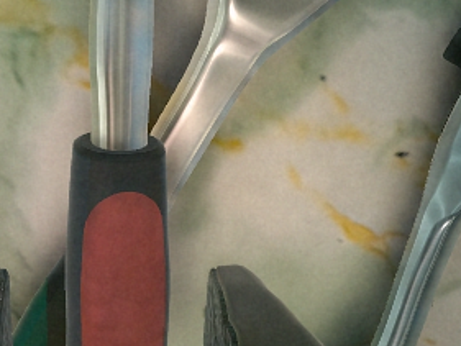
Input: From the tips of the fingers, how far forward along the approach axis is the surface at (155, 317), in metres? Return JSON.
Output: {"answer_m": 0.035}
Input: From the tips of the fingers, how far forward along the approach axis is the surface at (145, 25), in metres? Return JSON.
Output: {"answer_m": 0.049}
